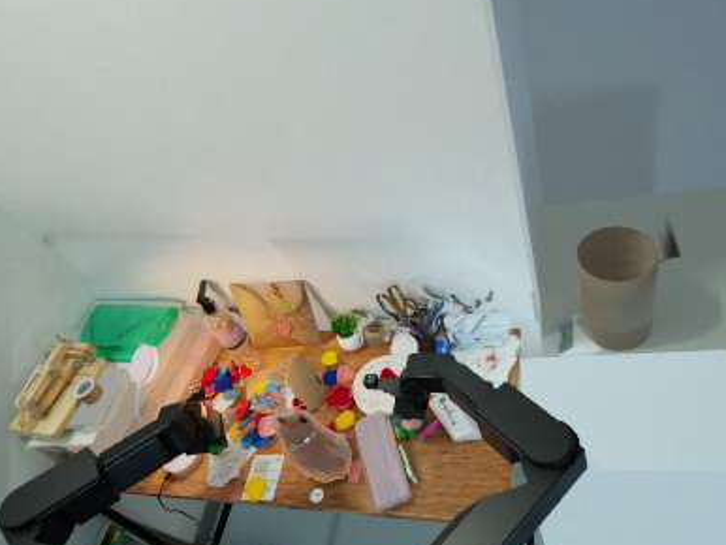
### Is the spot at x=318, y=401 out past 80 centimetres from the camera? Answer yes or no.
yes

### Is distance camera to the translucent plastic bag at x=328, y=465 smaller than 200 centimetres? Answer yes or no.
yes

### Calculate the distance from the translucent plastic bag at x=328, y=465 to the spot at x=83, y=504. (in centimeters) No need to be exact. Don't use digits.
forty-five centimetres

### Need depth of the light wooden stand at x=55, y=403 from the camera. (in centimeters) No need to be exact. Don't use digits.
one hundred forty-six centimetres

